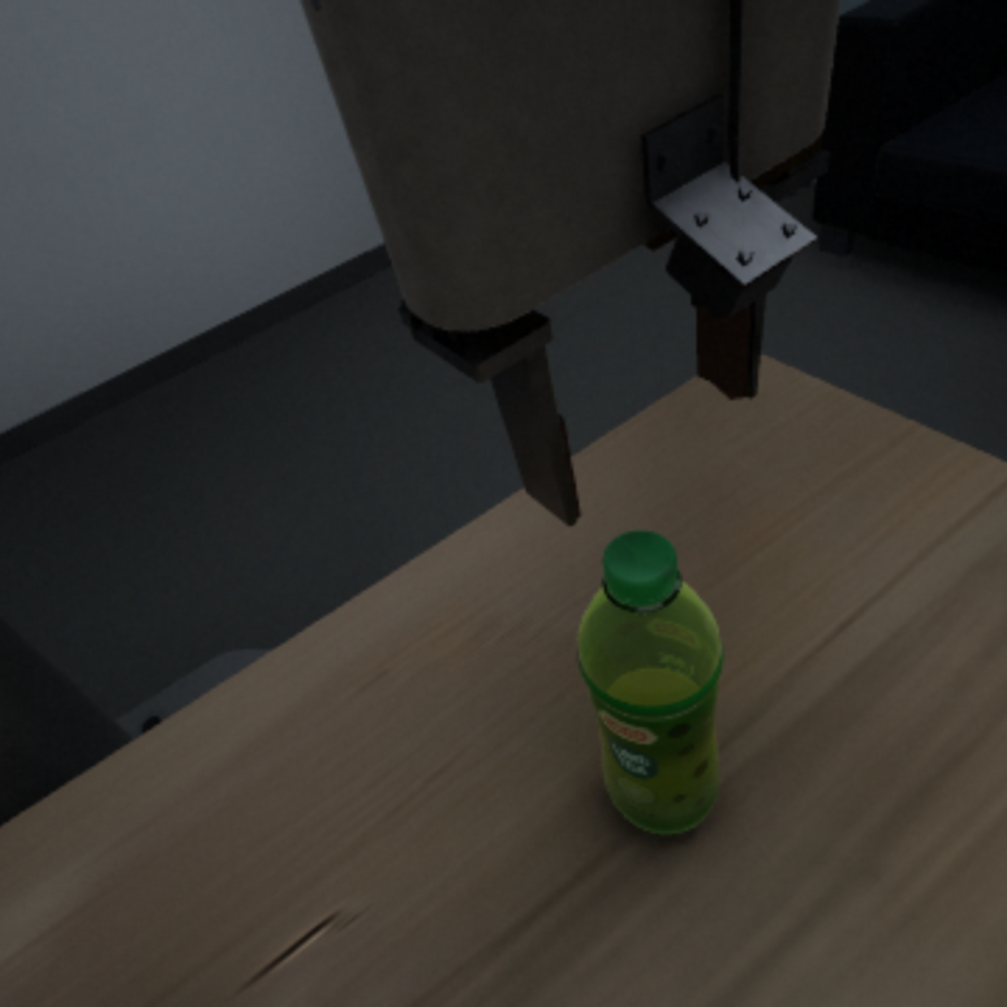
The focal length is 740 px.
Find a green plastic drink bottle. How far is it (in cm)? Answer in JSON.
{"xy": [647, 776], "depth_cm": 37.0}
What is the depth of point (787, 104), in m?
0.21
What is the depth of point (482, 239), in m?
0.18
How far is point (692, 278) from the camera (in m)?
0.20
